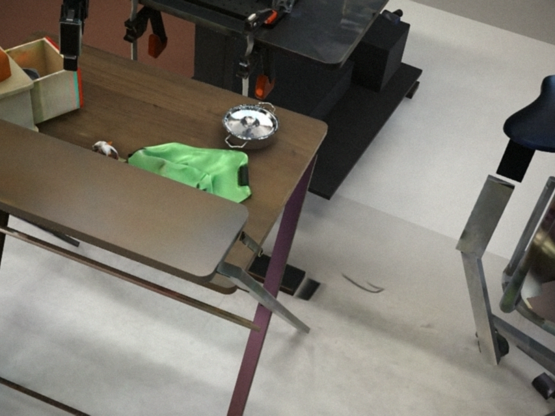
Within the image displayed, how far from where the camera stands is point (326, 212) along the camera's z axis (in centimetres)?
234.9

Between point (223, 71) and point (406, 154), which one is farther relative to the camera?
point (406, 154)

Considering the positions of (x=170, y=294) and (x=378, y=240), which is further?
(x=378, y=240)

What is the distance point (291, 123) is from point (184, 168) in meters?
0.252

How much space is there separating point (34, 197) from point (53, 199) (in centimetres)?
2.5

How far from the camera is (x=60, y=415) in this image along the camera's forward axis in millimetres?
1794

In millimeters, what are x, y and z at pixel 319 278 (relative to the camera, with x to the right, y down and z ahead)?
(114, 190, 2161)

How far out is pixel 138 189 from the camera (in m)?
1.138

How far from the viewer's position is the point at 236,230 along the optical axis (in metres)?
1.100

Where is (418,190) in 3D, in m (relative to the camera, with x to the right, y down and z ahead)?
(0.432, -0.055, 2.459)

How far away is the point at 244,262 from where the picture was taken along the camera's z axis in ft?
4.037

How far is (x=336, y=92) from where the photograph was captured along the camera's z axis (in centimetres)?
241.7

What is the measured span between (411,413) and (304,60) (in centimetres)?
88.1

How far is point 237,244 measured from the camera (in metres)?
1.256

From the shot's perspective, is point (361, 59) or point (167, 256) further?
point (361, 59)

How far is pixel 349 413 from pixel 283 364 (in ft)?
0.654

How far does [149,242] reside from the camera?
1.069 m
